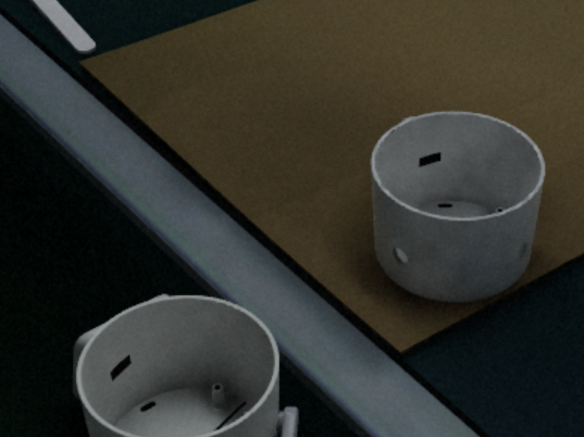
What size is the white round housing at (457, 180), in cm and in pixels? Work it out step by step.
Real size ≈ 10.3 cm
Edge pixels: (457, 112), (457, 302)
Apparent size = 302 − 112 = 190 px
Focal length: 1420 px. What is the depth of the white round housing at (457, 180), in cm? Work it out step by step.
Depth = focal length × real size / apparent size = 1420 × 10.3 / 190 = 77.0 cm
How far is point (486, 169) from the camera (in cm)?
76.4
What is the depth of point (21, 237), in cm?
77.2
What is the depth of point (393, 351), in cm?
71.0
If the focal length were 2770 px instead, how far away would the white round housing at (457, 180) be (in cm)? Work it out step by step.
Depth = focal length × real size / apparent size = 2770 × 10.3 / 190 = 150.2 cm
